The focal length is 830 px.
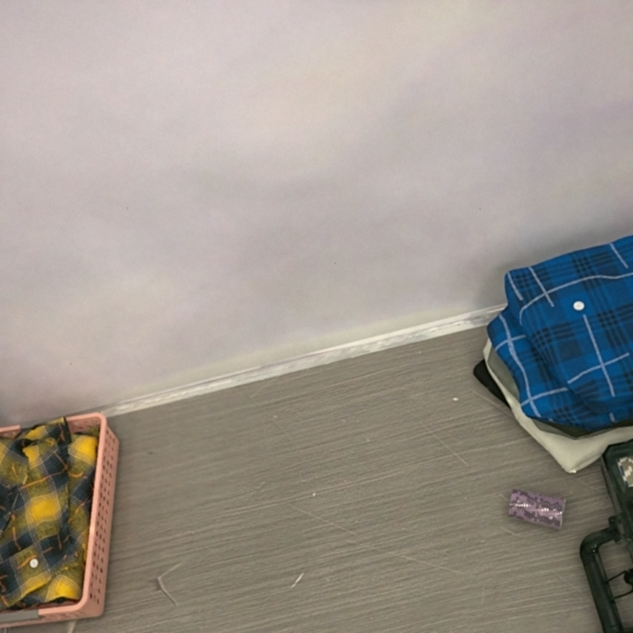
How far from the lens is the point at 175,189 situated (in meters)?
1.017

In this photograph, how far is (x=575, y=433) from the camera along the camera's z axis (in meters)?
1.085

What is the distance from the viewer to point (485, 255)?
3.978 feet

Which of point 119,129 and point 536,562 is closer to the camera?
point 119,129

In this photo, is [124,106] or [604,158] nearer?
[124,106]

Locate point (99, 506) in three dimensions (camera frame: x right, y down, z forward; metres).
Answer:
(-0.316, 0.276, 1.206)

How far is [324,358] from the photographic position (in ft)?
4.432

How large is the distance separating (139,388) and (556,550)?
69.2 centimetres

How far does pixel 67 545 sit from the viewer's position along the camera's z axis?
1.148 meters

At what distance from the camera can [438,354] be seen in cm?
128.5

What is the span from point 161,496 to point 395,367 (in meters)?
0.407

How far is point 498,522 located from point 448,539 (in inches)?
2.79

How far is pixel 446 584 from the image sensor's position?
1.091 m

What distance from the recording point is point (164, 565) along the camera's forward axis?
1.194 meters

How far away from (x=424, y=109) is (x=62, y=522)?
0.747m

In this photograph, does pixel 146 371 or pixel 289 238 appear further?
pixel 146 371

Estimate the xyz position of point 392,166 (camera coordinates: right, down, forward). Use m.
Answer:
(0.096, -0.187, 1.039)
